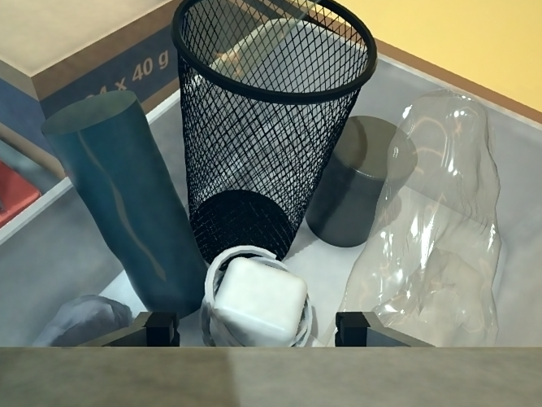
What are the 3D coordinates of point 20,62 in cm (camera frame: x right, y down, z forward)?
(-15.1, -8.5, 25.1)

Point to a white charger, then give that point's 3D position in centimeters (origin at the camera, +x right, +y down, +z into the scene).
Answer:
(271, 309), at (0.0, 4.5, 17.5)

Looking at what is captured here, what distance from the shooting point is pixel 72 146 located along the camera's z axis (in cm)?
15.1

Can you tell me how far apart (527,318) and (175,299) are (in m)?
0.193

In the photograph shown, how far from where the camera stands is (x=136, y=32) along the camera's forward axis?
28.2cm

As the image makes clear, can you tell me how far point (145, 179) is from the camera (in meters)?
0.168

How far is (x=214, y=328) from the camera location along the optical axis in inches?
7.28

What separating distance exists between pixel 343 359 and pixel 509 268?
235 mm

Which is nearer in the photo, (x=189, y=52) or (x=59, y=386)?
(x=59, y=386)

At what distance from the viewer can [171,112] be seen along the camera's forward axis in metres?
0.227

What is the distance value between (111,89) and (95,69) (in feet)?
0.077

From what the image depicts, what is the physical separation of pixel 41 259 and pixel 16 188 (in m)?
0.123

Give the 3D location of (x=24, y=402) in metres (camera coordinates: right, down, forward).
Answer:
(-0.053, 0.043, 0.088)

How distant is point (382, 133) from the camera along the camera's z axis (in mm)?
257

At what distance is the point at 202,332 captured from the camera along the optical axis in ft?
0.632

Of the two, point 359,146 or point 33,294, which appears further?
point 359,146

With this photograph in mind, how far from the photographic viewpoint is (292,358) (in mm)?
107

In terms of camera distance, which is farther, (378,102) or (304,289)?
(378,102)
